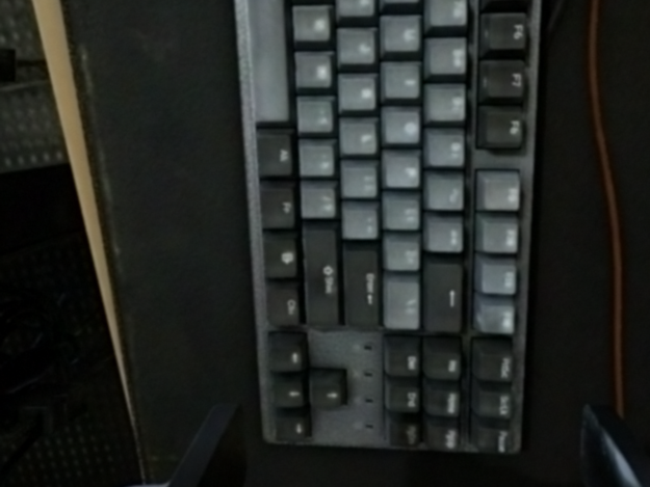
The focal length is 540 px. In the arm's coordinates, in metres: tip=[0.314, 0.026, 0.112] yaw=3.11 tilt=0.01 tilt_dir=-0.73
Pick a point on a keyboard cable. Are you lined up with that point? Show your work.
Keyboard cable: at (545, 37)
Spot straight below the gripper: (408, 291)
Gap right in the picture: about 0.063 m
Gap up in the picture: about 0.114 m
Picture right, in the arm's axes = (cos(yaw), sin(yaw)) = (cos(3.11), sin(3.11)) = (-1.000, 0.032)
Picture up, in the arm's axes = (-sin(yaw), cos(yaw)) = (-0.032, -1.000)
Move = gap right * picture right + gap up * picture up = 0.063 * (-1.000, 0.032) + 0.114 * (-0.032, -1.000) = (-0.067, -0.112) m
Target = tip + move = (0.314, 0.026) + (-0.067, -0.112) = (0.247, -0.086) m
Length of the move = sqrt((-0.067)^2 + (-0.112)^2) = 0.131 m
Lined up (within 0.02 m)? 0.131 >= 0.02, so no
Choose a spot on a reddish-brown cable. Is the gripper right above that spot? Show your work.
Reddish-brown cable: at (617, 279)
Spot straight below the gripper: (408, 291)
Gap right in the picture: about 0.106 m
Gap up in the picture: about -0.004 m
Picture right, in the arm's axes = (cos(yaw), sin(yaw)) = (cos(3.11), sin(3.11)) = (-1.000, 0.032)
Picture up, in the arm's axes = (-sin(yaw), cos(yaw)) = (-0.032, -1.000)
Move = gap right * picture right + gap up * picture up = 0.106 * (-1.000, 0.032) + (-0.004) * (-0.032, -1.000) = (-0.106, 0.007) m
Target = tip + move = (0.314, 0.026) + (-0.106, 0.007) = (0.208, 0.033) m
Length of the move = sqrt((-0.106)^2 + 0.007^2) = 0.106 m
Lined up (within 0.02 m)? 0.106 >= 0.02, so no
